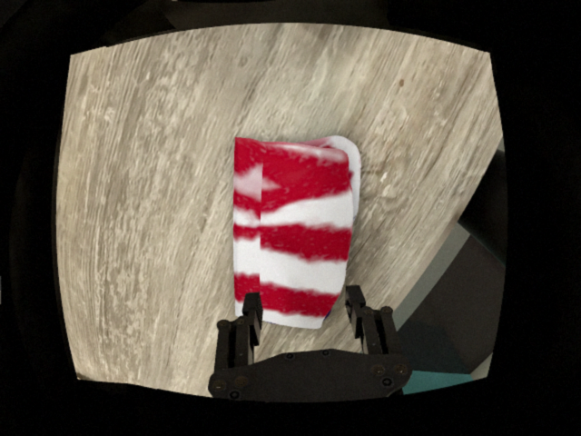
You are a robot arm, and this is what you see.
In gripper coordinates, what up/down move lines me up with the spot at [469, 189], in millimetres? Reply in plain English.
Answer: The gripper's vertical error to the spot at [469, 189], expressed in its own frame, is 35 mm up.
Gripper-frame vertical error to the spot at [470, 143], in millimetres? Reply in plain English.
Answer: The up/down offset of the spot at [470, 143] from the tool axis, in the gripper's own frame, is 86 mm up.
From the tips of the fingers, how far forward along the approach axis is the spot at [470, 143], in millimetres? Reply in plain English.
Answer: Moving straight along its axis, the tool tip reaches the level of the spot at [470, 143] after 115 mm.
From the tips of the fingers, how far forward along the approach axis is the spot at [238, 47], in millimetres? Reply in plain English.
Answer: Moving straight along its axis, the tool tip reaches the level of the spot at [238, 47] after 113 mm.
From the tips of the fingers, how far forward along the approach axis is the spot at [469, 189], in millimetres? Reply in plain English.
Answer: Moving straight along its axis, the tool tip reaches the level of the spot at [469, 189] after 115 mm.
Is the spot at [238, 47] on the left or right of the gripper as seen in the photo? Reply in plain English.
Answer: The spot at [238, 47] lies to the gripper's left.
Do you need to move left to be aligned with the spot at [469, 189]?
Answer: No.
